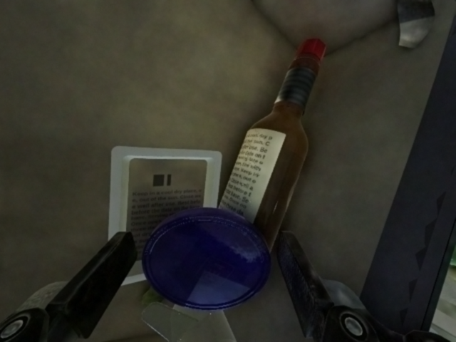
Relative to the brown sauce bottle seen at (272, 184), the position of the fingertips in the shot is lower.
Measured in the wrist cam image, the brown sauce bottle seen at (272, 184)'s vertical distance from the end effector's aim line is 2.8 cm up.
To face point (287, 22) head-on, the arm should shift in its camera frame up.
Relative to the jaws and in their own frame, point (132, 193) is 5.6 cm to the left, 1.9 cm up and 1.4 cm forward.
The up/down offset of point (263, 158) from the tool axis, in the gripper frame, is 4.4 cm up.
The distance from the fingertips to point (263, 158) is 6.0 cm.
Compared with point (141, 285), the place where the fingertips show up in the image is higher.
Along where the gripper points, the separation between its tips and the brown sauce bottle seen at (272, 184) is 1.0 cm.
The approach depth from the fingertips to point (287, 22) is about 8.8 cm.
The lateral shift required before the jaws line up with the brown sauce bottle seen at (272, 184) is 4.3 cm to the right.
